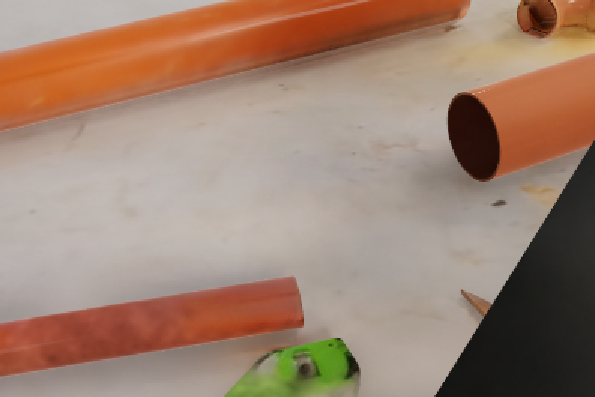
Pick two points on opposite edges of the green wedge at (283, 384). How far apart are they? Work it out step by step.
True size ≈ 11.4 cm
Edges: (234, 384), (360, 384)
Apparent size = 360 - 234 = 126 px
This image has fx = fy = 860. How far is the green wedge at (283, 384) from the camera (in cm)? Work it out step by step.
Depth = focal length · true size / apparent size = 860 · 11.4 / 126 = 77.8 cm
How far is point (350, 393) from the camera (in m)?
0.77
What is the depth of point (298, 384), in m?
0.78
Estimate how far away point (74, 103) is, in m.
1.20
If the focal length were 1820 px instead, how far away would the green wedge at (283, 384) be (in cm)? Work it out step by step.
Depth = focal length · true size / apparent size = 1820 · 11.4 / 126 = 164.7 cm
